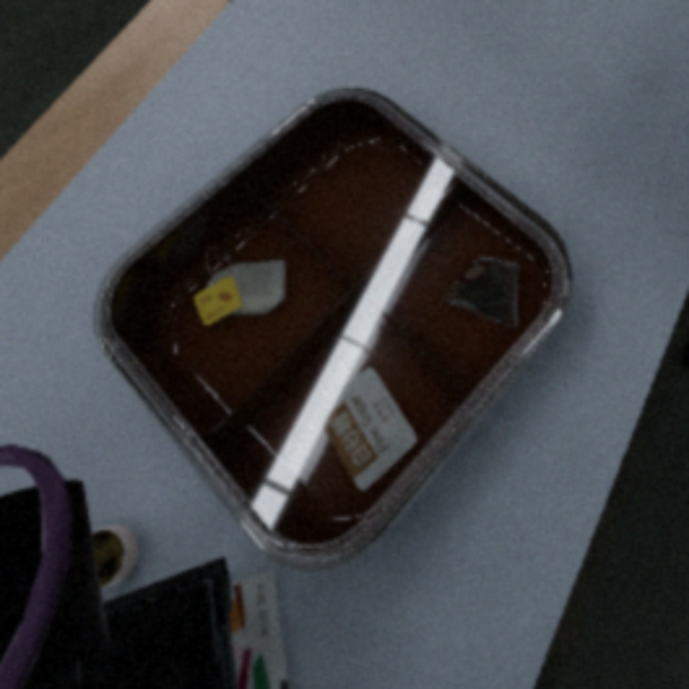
the clear rounded-square panel @ (x=341, y=339) compared to the spot at pixel (x=89, y=570), nearer ... the spot at pixel (x=89, y=570)
camera depth of the spot at pixel (x=622, y=672) ... 0.871 metres
closer to viewer the spot at pixel (x=633, y=230) vs the spot at pixel (x=63, y=518) ... the spot at pixel (x=63, y=518)
depth at the spot at pixel (x=253, y=1) ... 0.535 metres
depth at the spot at pixel (x=344, y=614) ... 0.427 metres
the spot at pixel (x=622, y=672) ↔ the clear rounded-square panel @ (x=341, y=339) distance ... 0.803 metres
camera depth of the spot at pixel (x=526, y=666) ... 0.386 metres
